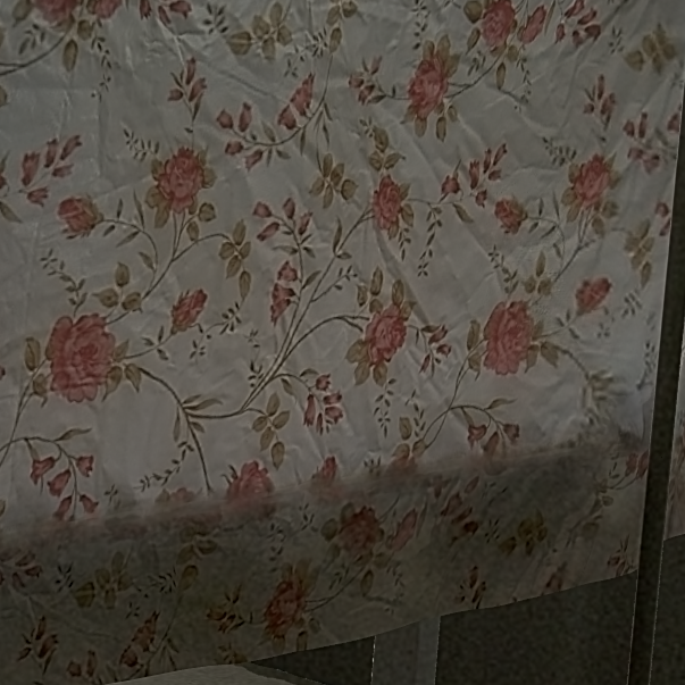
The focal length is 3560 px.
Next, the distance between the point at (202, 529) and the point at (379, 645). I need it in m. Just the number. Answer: 0.9
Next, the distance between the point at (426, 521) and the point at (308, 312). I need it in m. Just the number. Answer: 0.3
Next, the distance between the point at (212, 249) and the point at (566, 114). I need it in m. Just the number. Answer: 0.5
